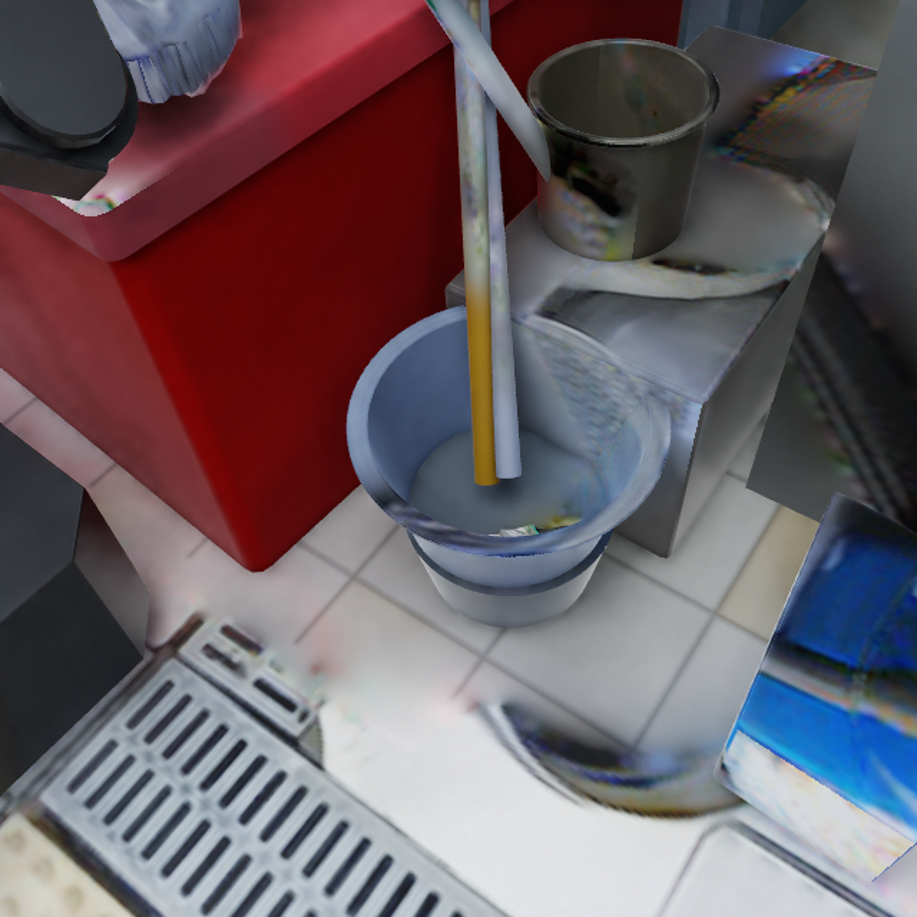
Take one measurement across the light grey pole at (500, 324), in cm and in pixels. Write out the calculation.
Physical size ≈ 39.0 cm
Edges: (488, 97), (509, 478)
Apparent size = √((509 - 488)² + (478 - 97)²) = 382 px
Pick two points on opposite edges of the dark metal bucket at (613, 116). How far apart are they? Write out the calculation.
Physical size ≈ 24.0 cm
Edges: (623, 39), (623, 260)
Apparent size = 260 - 39 = 221 px
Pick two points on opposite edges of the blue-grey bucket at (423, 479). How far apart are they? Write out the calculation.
Physical size ≈ 29.7 cm
Edges: (348, 405), (612, 532)
Apparent size = √((612 - 348)² + (532 - 405)²) = 293 px
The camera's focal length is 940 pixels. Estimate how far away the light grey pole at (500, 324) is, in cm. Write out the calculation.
Distance = focal length · physical size / apparent size = 940 · 39.0 / 382 = 96.0 cm
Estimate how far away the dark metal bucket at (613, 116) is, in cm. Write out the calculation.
Distance = focal length · physical size / apparent size = 940 · 24.0 / 221 = 102.1 cm
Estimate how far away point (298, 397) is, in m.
1.040
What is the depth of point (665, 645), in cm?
107.6
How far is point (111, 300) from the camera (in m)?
0.839
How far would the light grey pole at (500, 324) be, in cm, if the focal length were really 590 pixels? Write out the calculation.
Distance = focal length · physical size / apparent size = 590 · 39.0 / 382 = 60.2 cm
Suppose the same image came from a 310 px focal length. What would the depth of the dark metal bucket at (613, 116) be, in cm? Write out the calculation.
Distance = focal length · physical size / apparent size = 310 · 24.0 / 221 = 33.7 cm
